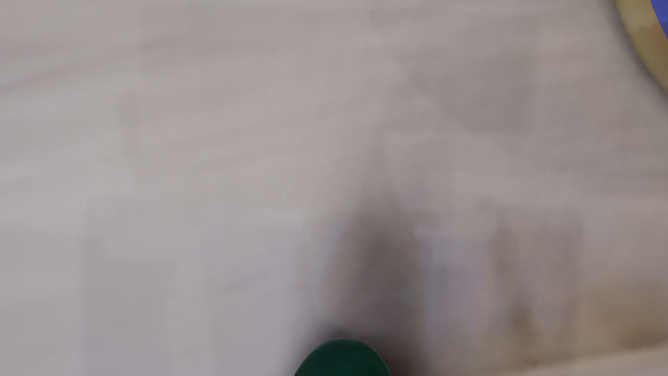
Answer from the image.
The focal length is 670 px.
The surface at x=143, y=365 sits 16.7 centimeters from the camera.
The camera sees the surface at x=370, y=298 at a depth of 16.6 centimeters.
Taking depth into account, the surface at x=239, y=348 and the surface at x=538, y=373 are 7.6 centimeters apart.
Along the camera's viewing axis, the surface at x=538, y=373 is 16.8 centimeters out.
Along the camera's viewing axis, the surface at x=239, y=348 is 16.7 centimeters out.
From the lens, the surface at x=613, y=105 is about 16.3 centimeters away.
